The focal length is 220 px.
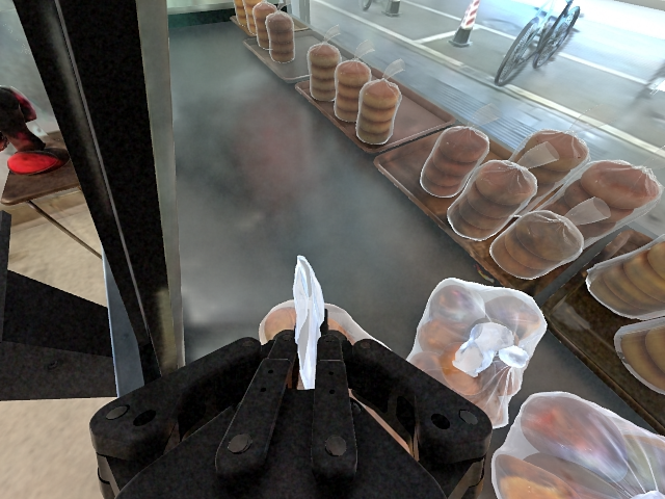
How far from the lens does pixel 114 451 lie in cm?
6.5

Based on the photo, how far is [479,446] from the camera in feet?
0.22

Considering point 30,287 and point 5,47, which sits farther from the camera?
point 5,47

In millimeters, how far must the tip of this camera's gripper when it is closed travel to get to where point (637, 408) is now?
401

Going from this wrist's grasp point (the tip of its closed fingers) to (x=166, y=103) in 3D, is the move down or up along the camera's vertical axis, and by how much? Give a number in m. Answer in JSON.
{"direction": "up", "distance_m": 0.083}

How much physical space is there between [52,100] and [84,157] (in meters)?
0.03

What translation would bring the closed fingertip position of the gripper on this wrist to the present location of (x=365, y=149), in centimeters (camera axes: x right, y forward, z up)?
(8.7, 33.9, 27.8)

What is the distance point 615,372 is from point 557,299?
10.1cm

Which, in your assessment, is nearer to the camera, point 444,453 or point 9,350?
point 444,453

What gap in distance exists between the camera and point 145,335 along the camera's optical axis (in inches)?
10.46

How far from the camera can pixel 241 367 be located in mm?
105

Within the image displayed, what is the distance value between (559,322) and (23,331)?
2.629ft

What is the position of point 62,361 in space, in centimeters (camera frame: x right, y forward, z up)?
(-48.0, 39.6, -19.9)

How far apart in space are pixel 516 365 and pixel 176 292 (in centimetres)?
26.7

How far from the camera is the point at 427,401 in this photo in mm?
78

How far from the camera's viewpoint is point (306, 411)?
7.7 centimetres

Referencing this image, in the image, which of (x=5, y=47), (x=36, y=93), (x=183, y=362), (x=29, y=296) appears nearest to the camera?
(x=183, y=362)

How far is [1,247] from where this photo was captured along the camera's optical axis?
1.038ft

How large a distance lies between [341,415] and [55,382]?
26.63 inches

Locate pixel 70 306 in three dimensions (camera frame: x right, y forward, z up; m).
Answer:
(-0.520, 0.441, -0.112)

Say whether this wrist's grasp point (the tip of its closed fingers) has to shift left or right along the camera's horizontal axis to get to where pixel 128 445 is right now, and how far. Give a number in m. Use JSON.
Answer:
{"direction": "left", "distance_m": 0.045}

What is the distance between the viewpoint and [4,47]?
81.6 cm

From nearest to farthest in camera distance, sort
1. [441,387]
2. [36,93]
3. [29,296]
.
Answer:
[441,387], [29,296], [36,93]

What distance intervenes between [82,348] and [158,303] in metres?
0.54

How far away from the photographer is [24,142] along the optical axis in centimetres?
83.5

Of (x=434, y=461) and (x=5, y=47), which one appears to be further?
(x=5, y=47)

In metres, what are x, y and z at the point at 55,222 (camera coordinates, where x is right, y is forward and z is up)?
(-1.144, 0.920, 0.109)
